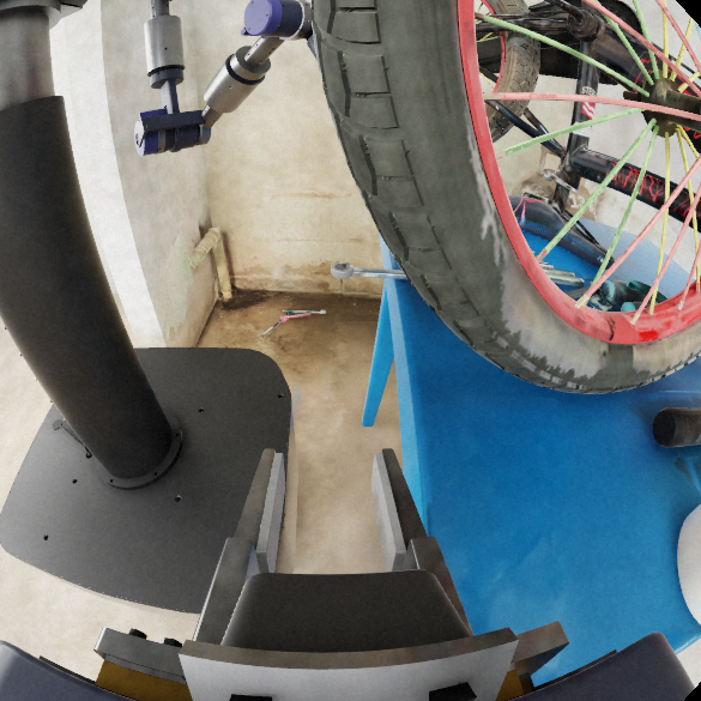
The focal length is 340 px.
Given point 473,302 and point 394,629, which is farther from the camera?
point 473,302

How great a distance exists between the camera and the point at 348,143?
0.115 m

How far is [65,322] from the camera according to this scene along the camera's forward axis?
0.293 metres

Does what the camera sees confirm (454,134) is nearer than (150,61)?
Yes

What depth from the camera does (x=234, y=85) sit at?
1.313 feet

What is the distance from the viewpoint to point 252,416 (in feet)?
2.067

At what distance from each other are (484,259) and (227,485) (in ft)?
1.735

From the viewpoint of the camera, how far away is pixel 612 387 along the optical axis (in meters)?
0.206

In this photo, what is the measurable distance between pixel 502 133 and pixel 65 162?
65.0 centimetres

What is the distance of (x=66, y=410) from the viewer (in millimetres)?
354

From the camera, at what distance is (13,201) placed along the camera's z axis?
0.190m

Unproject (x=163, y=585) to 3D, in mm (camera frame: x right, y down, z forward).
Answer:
(-267, 347, 369)

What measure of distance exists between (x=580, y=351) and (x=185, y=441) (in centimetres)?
61.5

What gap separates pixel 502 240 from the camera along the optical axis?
0.457 feet

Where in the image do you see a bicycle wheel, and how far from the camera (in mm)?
[406, 140], 104 mm

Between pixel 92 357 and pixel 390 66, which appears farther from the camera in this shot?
pixel 92 357

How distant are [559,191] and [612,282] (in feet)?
0.601

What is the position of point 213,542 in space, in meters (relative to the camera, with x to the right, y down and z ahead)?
(-0.203, 0.292, 0.438)
